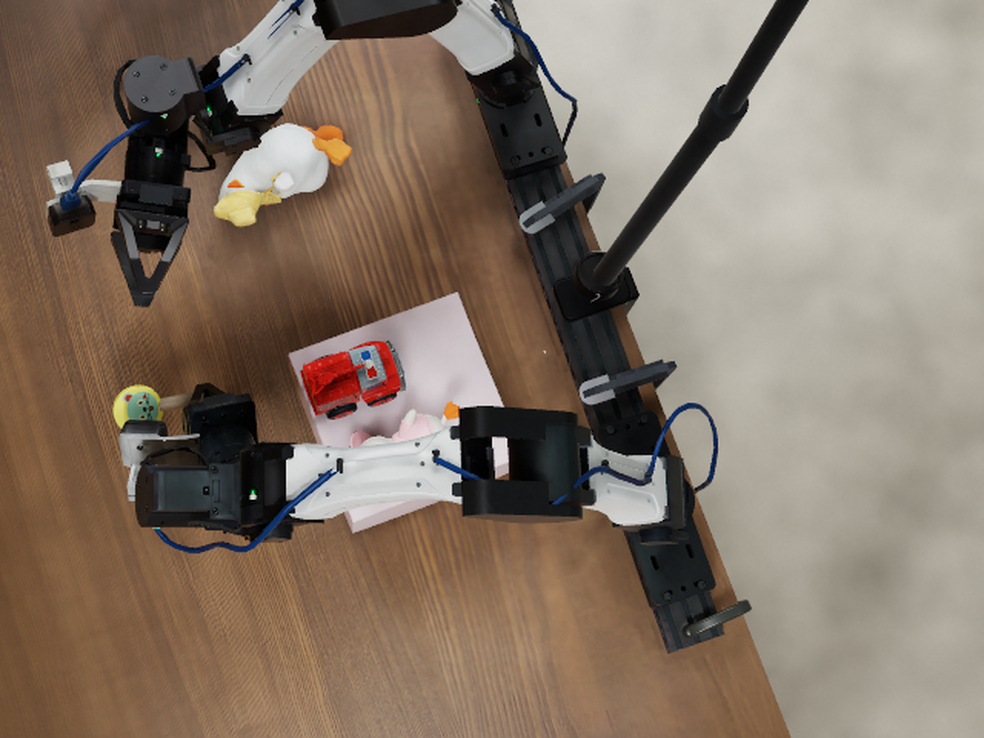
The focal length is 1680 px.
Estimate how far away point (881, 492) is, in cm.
261.3
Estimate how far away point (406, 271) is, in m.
1.855
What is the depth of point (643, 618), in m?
1.799
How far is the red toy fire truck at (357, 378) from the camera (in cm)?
169.7
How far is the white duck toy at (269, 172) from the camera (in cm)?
190.8
